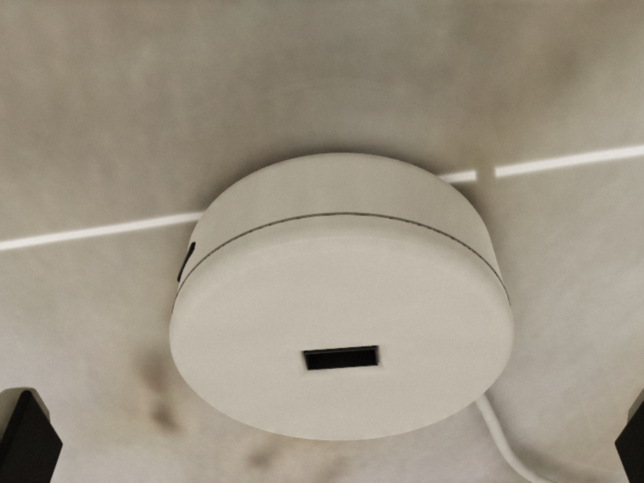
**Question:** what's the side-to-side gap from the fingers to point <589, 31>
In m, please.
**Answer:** 0.036m to the right

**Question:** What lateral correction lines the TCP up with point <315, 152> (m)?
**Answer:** 0.004m to the left

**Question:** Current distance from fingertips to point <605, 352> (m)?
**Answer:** 0.076m

